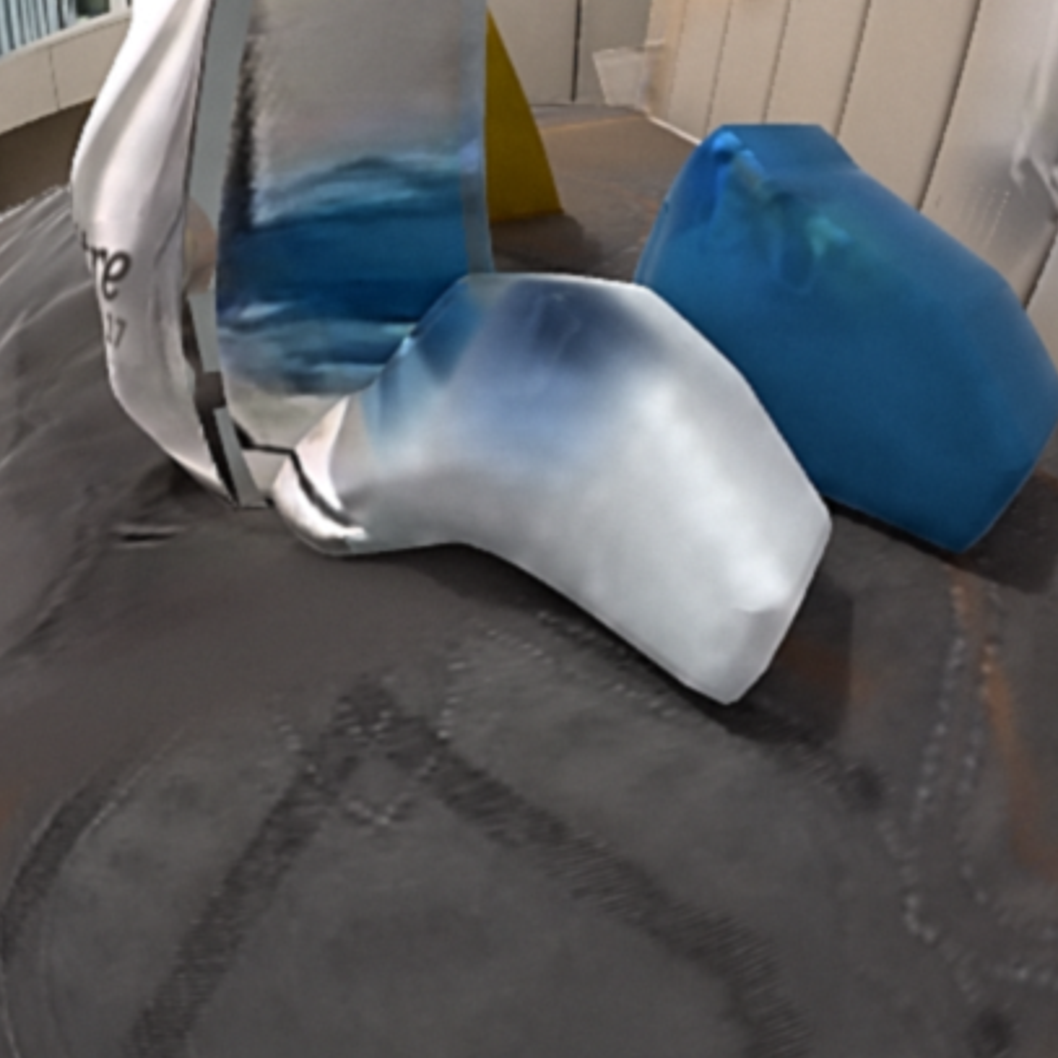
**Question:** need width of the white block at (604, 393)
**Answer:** 12.1 cm.

